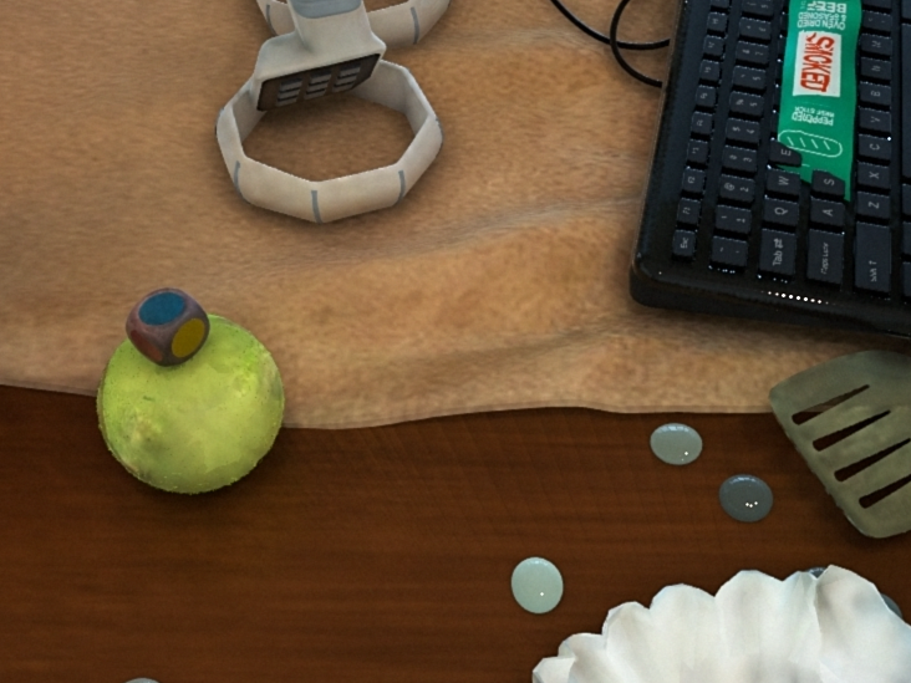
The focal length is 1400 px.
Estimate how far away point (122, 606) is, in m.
0.484
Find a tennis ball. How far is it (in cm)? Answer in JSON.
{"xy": [189, 432], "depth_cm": 47.2}
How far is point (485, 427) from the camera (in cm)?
54.1
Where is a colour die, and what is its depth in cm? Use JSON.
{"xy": [163, 324], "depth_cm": 45.8}
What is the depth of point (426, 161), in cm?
60.5
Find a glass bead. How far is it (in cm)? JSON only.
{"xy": [685, 444], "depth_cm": 53.3}
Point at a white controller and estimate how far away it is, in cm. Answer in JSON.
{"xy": [340, 54], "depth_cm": 59.0}
